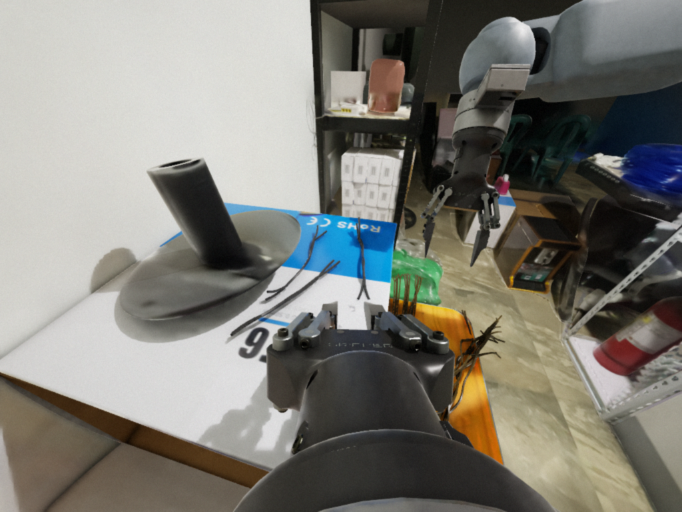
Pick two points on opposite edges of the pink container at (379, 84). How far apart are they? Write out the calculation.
Actual size ≈ 12.9 cm
Opposite edges: (368, 83), (402, 87)
Size in the image = √((402 - 368)² + (87 - 83)²) = 34 px
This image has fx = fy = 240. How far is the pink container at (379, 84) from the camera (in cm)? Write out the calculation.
Distance from the camera = focal length · actual size / size in the image = 240 · 12.9 / 34 = 91.1 cm
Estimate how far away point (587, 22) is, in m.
0.291
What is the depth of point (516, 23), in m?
0.308
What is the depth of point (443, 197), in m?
0.372
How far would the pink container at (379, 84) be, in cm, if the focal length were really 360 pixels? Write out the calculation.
Distance from the camera = focal length · actual size / size in the image = 360 · 12.9 / 34 = 136.6 cm
